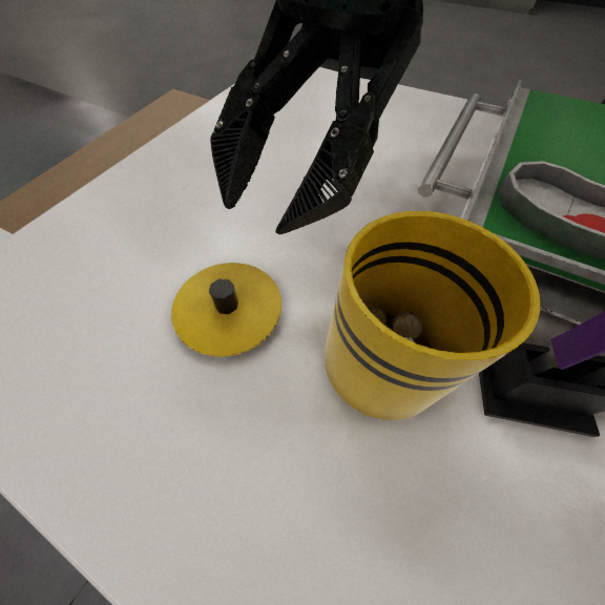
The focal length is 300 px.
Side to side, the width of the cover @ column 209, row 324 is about nine centimetres.
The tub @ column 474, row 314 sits seventeen centimetres from the camera.
